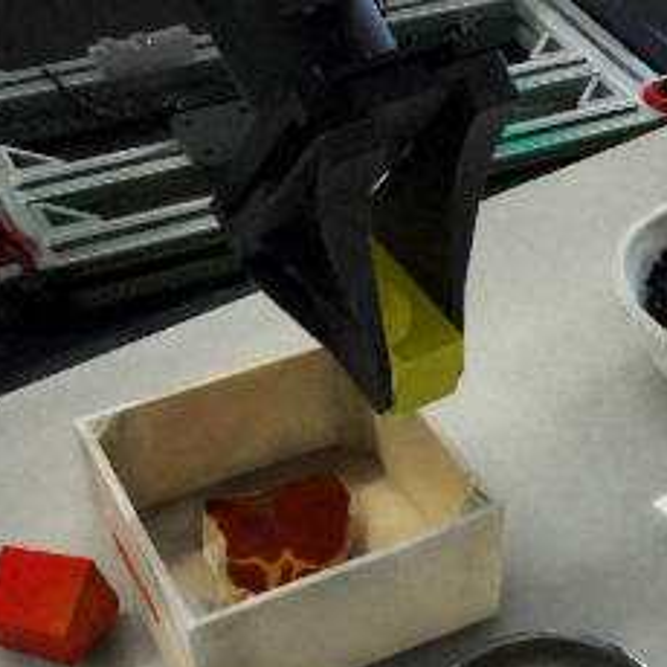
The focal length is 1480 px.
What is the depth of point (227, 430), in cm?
66.9
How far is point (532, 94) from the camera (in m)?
1.085
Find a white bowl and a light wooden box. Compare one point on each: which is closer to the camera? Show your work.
White bowl: at (639, 253), depth: about 75.7 cm
Light wooden box: at (430, 500), depth: about 65.8 cm
Depths: 65.8 < 75.7
Closer to the camera: light wooden box
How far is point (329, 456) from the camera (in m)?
0.702
